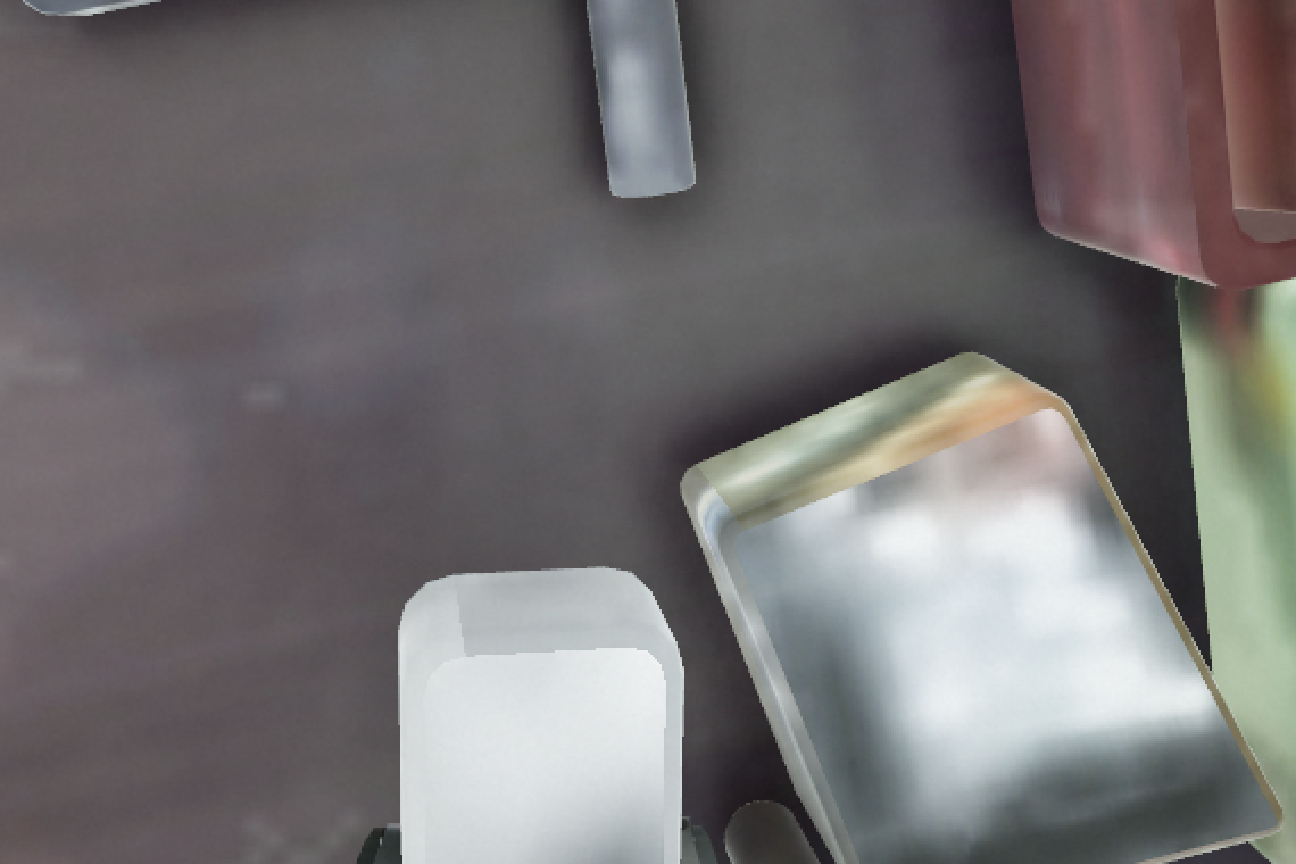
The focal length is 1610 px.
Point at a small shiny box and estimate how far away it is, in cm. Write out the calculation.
Position in the image: (1083, 715)
Endpoints: (775, 736), (1159, 576)
Size in pixels = √((1159 − 775)² + (736 − 576)²) = 416 px
Real size ≈ 4.7 cm
Depth = focal length × real size / size in pixels = 1610 × 4.7 / 416 = 18.2 cm
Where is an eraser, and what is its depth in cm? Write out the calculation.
Position in the image: (533, 749)
Endpoints: (400, 737), (681, 737)
Size in pixels = 681 − 400 = 281 px
Real size ≈ 1.9 cm
Depth = focal length × real size / size in pixels = 1610 × 1.9 / 281 = 10.9 cm
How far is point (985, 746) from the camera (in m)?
0.178
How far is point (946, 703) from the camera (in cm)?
17.8
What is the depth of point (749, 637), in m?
0.184
